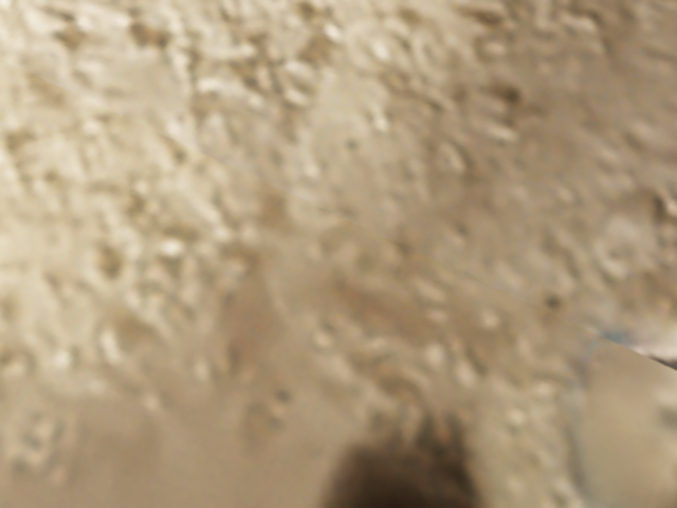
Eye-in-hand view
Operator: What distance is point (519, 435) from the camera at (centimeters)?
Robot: I'd estimate 13.0 cm.
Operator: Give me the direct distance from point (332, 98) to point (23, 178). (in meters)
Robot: About 0.074 m, straight-line.
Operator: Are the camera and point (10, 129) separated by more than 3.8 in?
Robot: Yes
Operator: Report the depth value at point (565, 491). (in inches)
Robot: Looks like 5.0 in.
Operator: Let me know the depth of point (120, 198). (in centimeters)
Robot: Estimated at 14.4 cm.
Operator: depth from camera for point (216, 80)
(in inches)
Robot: Around 6.0 in.
